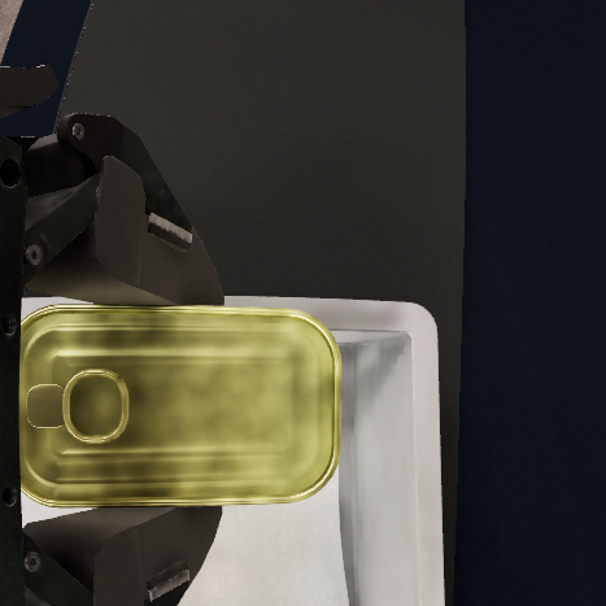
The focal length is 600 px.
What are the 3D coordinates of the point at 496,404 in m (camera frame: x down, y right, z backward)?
(0.071, 0.137, -0.405)

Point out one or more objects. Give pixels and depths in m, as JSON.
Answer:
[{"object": "gold rectangular can", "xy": [104, 370], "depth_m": 0.159}]

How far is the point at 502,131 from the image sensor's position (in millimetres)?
444

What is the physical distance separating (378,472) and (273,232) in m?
0.169

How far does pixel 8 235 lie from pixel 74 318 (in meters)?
0.084

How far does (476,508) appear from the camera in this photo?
39.0cm

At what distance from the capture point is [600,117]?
46.6cm

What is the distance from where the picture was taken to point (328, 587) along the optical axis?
14.07 inches

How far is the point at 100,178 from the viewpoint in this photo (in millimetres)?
125

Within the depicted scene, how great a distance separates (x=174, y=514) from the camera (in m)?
0.153

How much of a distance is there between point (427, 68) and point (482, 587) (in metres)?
0.395

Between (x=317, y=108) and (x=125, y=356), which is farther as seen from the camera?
(x=317, y=108)

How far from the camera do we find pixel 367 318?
285mm

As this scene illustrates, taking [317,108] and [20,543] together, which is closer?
[20,543]

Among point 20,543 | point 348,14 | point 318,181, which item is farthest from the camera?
point 348,14

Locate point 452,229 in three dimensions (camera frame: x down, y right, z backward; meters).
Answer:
(-0.055, 0.105, -0.419)

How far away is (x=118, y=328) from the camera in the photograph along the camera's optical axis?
0.535 feet

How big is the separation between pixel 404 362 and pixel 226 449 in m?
0.152
